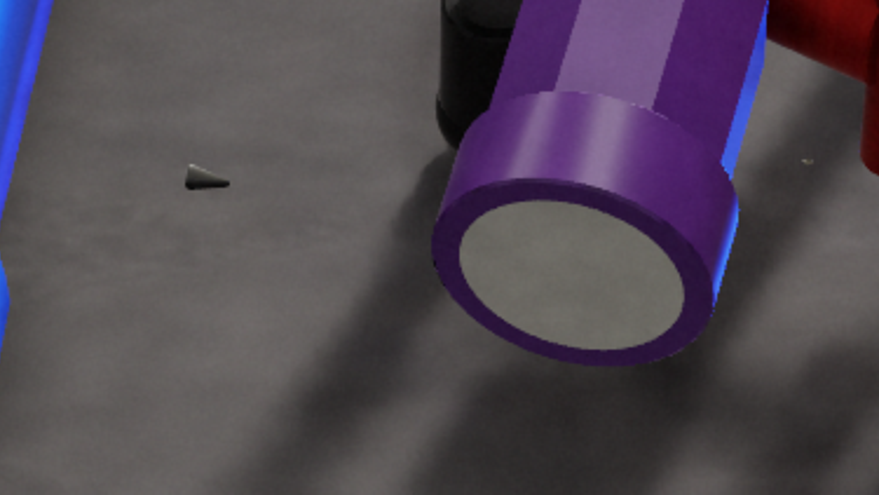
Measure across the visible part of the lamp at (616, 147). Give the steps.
Physical span: about 2.1 cm
Opposite edges: (485, 110), (730, 179)
Span in the image = sqrt((730 - 485)^2 + (179 - 110)^2) = 255 px
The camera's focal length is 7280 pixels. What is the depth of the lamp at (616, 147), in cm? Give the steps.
Depth = focal length * physical span / span in the image = 7280 * 2.1 / 255 = 60.0 cm
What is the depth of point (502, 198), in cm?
59.6
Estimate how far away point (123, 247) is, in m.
0.66
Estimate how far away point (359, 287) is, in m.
0.65
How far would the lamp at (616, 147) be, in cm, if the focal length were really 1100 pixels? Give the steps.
Depth = focal length * physical span / span in the image = 1100 * 2.1 / 255 = 9.1 cm
